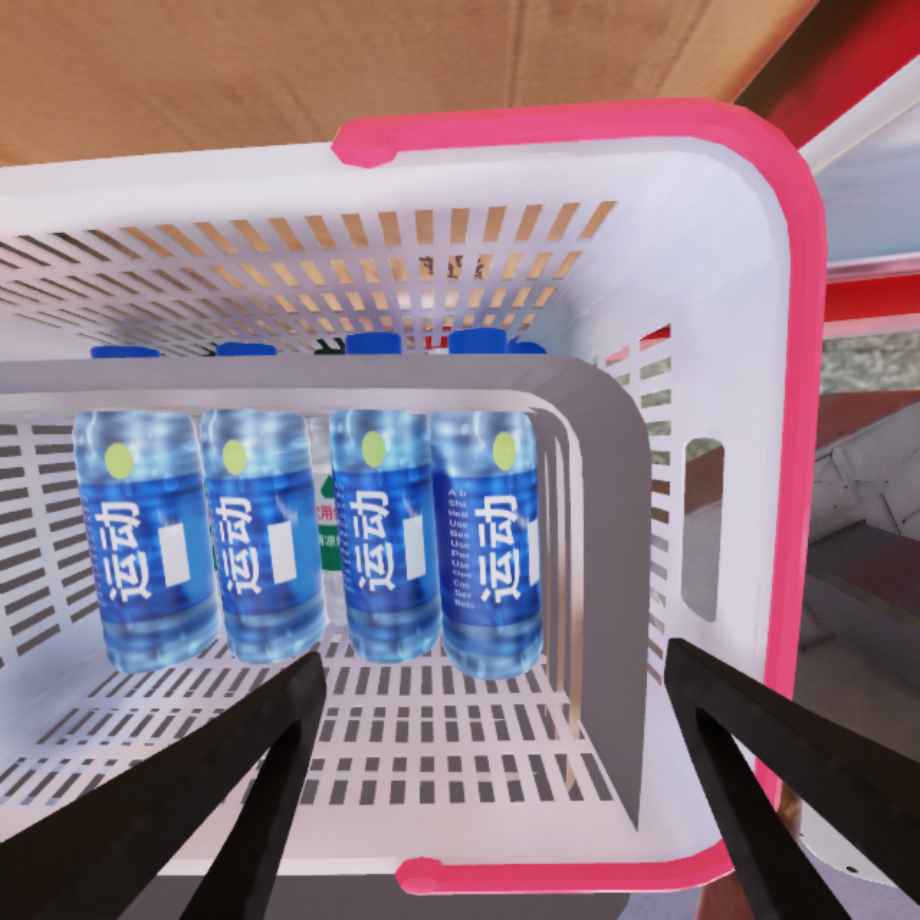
Prompt: If the end effector should aim straight at pixel (548, 308), what in-plane move is needed? A rough figure will do.
Response: 4 cm to the right and 9 cm up.

Prompt: What advance is still needed to bring the fingertips level with the full white basket at (712, 240)? A rough figure will do.
Response: It's 9 cm.

Prompt: how far left right up down to get on the full white basket at (712, 240)
A rough figure will do.
Response: Move 8 cm to the right and 11 cm up.

Prompt: If the jaws kept going straight ahead, would they pass within 4 cm of the blue drink bottle at (496, 513)?
Response: yes

Prompt: Is the gripper going to be short of the blue drink bottle at (496, 513) even after moving 9 cm in the direction it points?
Response: yes

Prompt: How far do I need to slide sideways to line up with pixel (578, 25)? A rough figure will do.
Response: Probably 4 cm to the right.

Prompt: Work out how much the end effector should move sideways and vertically to point at pixel (466, 876). A rough figure will do.
Response: Needs 1 cm to the left and 14 cm down to point at pixel (466, 876).

